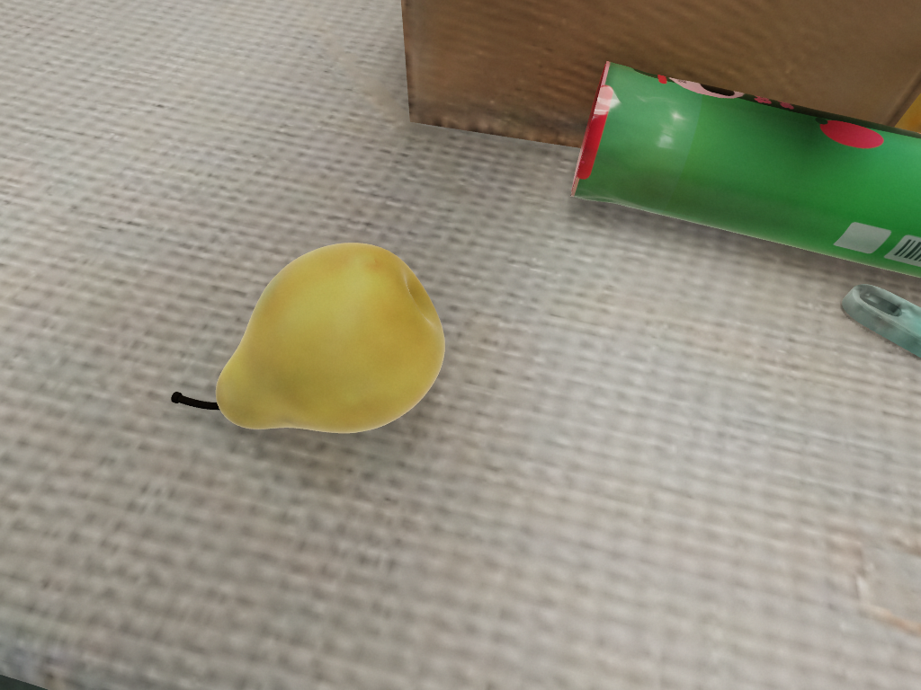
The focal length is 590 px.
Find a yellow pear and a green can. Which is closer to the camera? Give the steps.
Yellow pear: at (366, 318), depth ~ 20.1 cm
Green can: at (824, 209), depth ~ 29.1 cm
Comparison: 20.1 < 29.1
Closer to the camera: yellow pear
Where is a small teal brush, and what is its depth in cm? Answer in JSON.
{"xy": [896, 320], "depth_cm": 29.8}
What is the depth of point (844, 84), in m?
0.32
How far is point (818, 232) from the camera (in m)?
0.30
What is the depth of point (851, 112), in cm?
33.3
